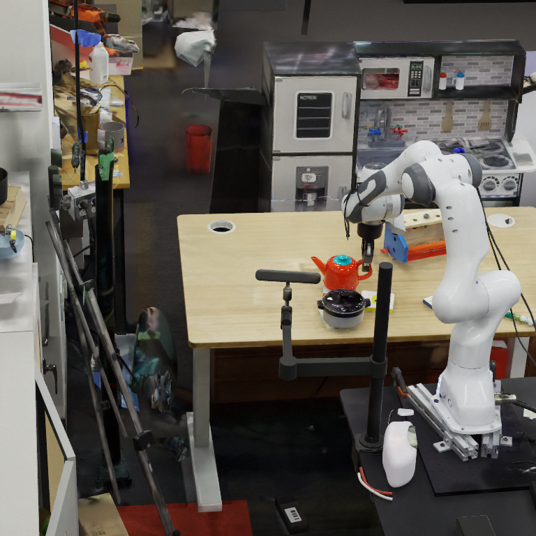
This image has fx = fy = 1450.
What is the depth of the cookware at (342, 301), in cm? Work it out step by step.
True span ≈ 12.8 cm
Opposite edges: (321, 301), (365, 301)
Apparent span = 365 − 321 = 44 px
Depth = focal length × true span ÷ apparent span = 1450 × 12.8 ÷ 44 = 421.8 cm
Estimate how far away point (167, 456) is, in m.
5.01
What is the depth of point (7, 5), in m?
4.25
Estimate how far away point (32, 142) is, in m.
4.48
